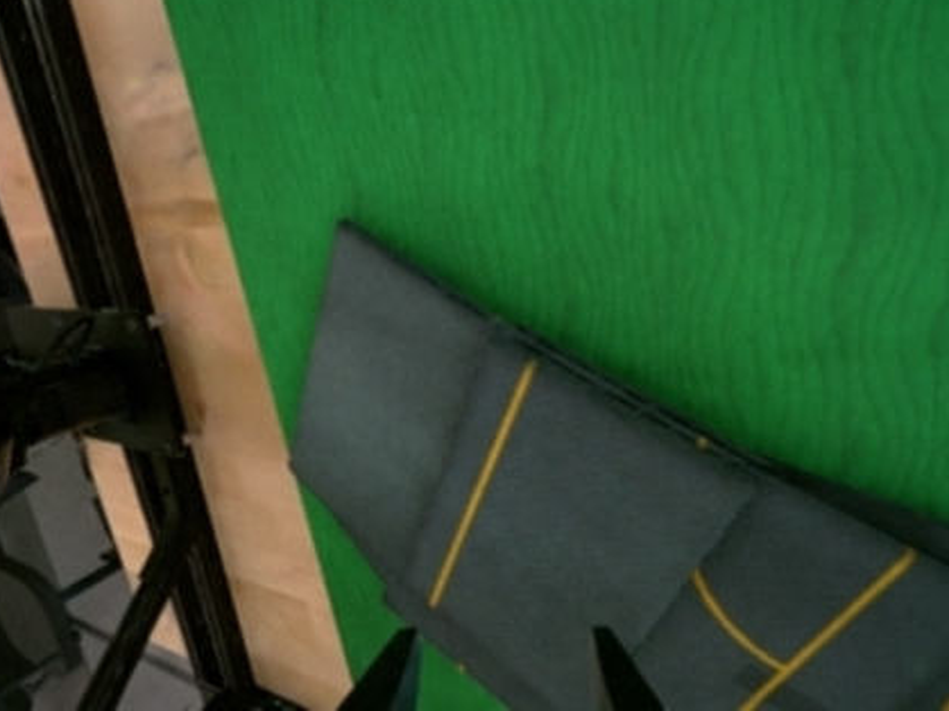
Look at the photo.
[request] Tell me the distance between the camera and the spot at pixel (211, 28). A rough figure will do. Answer in a sentence.
[reply] In this image, the depth of the spot at pixel (211, 28) is roughly 8 inches.
[request] In the direction the fingers point, how far is the spot at pixel (519, 696) ahead of the jaws? A rough figure will do. Answer in a sentence.
[reply] Counting only the direction the gripper points, the spot at pixel (519, 696) is ahead of the jaw tips by 2 inches.
[request] Estimate the distance from the fingertips to the spot at pixel (852, 501). A rough figure will do. Answer in a sentence.
[reply] Measured at the fingertips, my distance to the spot at pixel (852, 501) is 4 inches.
[request] Is the spot at pixel (211, 28) on the gripper's right or left side? Answer in a sentence.
[reply] With respect to the fingers, the spot at pixel (211, 28) is located on the left.
[request] In the wrist camera image, what side-to-side and up-down translation aligns the tool tip with the spot at pixel (519, 696)? A rough figure will do. Answer in a sentence.
[reply] Aiming the tool tip at the spot at pixel (519, 696) without moving forward requires 0 inches to the right and 4 inches down.
